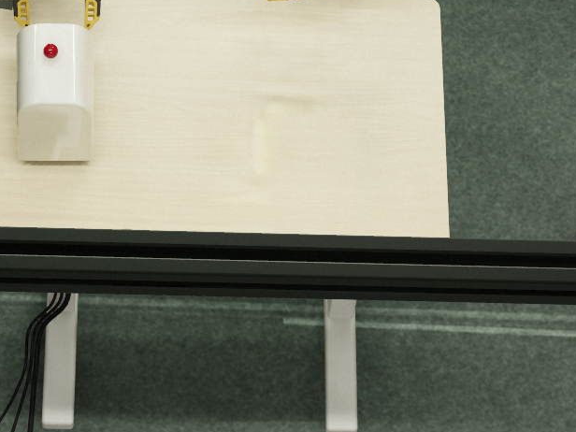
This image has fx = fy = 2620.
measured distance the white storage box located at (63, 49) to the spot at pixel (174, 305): 0.90 m
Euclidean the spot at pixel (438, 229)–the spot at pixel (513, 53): 1.06 m
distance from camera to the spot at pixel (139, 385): 5.02 m
